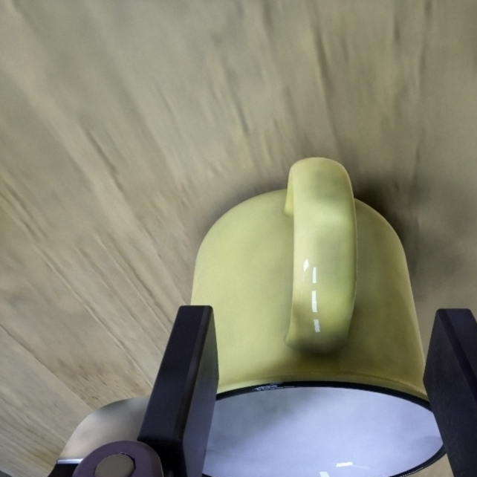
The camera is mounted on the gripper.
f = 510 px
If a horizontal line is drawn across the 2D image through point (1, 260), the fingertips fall below it.
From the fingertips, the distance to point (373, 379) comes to 0.028 metres.
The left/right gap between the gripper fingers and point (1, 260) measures 0.133 metres to the left.
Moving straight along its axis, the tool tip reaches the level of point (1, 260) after 0.105 metres.
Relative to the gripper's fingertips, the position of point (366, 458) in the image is lower.
